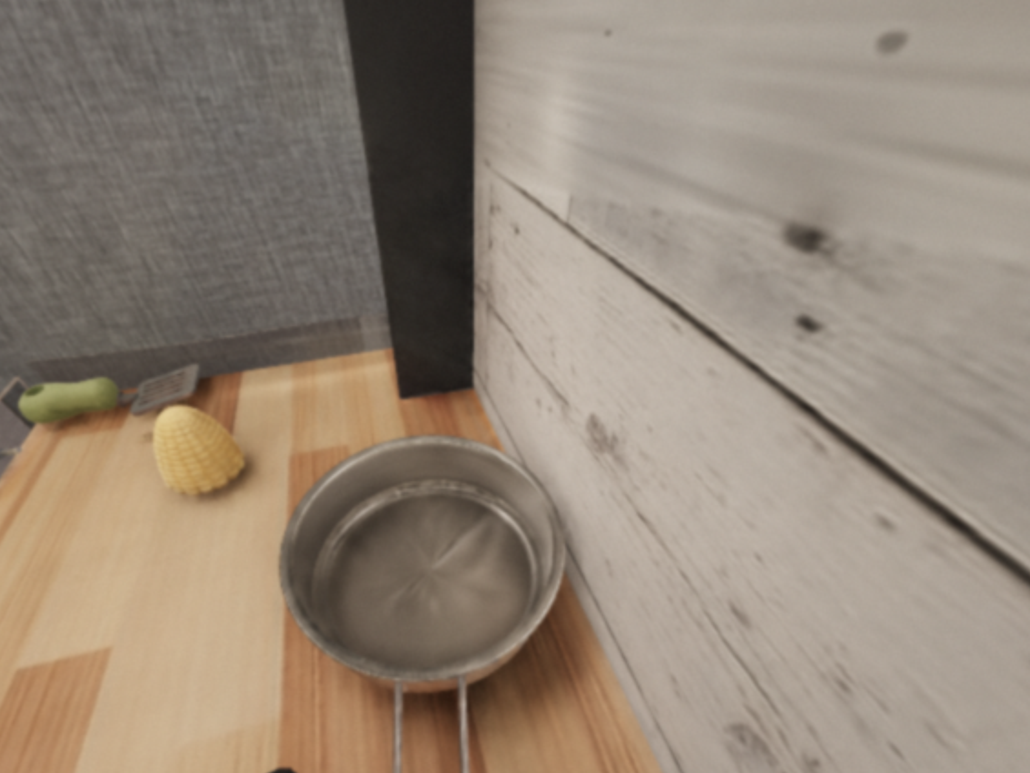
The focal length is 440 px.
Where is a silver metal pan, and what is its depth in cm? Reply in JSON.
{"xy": [423, 573], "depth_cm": 17.9}
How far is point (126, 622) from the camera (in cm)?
16.8
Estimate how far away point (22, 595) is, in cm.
17.7
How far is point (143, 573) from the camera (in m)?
0.183
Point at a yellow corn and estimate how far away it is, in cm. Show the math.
Position in the image: (188, 431)
Edge pixels: (173, 406), (214, 488)
Size in pixels = sqrt((214 - 173)^2 + (488 - 406)^2) = 92 px
Actual size ≈ 4.1 cm
Depth = focal length * actual size / size in pixels = 440 * 4.1 / 92 = 19.6 cm
